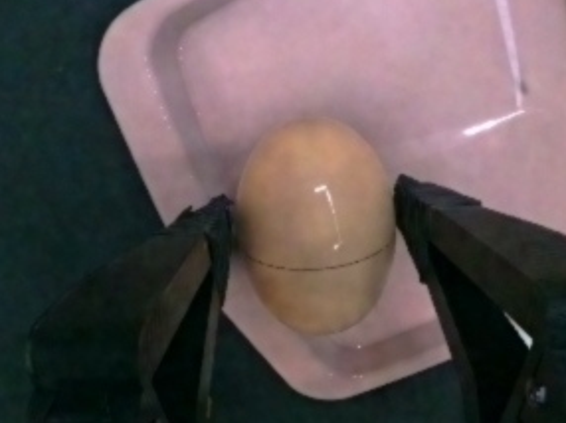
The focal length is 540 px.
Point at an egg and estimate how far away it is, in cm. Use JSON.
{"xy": [313, 172], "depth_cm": 12.1}
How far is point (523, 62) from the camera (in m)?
0.146
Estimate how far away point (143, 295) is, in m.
0.087
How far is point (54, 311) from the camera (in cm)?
8.1
